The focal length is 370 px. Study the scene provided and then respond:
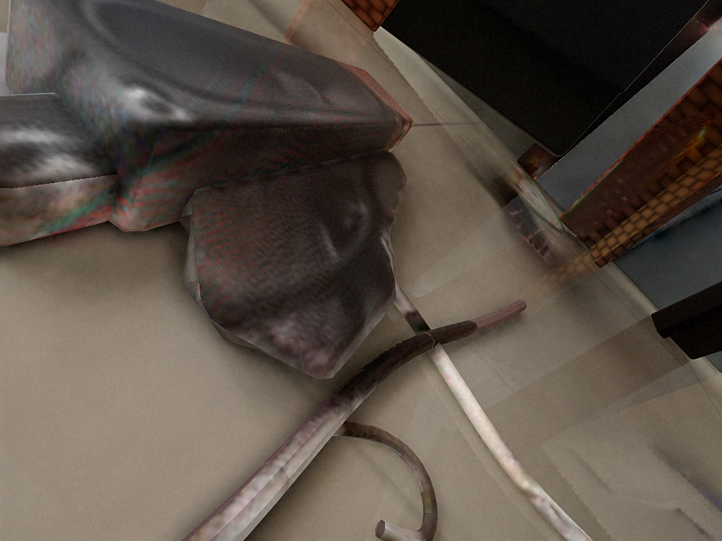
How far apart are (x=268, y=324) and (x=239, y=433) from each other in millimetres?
21

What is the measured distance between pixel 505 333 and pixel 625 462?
0.248 ft

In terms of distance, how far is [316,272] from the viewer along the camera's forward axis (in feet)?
0.277

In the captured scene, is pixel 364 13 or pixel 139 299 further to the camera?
pixel 364 13

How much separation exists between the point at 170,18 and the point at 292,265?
0.069m

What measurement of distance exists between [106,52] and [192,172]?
0.024 m

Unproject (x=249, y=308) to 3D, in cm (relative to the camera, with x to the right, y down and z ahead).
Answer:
(-2.0, 0.7, 6.7)

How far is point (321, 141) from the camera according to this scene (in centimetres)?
11.5

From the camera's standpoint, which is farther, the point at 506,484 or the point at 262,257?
the point at 506,484

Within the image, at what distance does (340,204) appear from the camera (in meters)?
0.111

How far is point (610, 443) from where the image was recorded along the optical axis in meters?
0.165

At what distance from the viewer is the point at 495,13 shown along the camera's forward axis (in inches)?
19.31

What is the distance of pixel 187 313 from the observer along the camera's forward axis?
0.249ft

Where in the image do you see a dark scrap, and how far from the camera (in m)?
(291, 248), 0.084 m

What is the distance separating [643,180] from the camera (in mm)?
457

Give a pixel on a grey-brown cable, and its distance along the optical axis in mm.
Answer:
(306,439), 68 mm

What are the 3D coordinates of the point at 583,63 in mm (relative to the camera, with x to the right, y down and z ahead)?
(285, -266, 475)

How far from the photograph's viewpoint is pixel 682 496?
0.587ft

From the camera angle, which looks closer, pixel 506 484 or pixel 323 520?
pixel 323 520
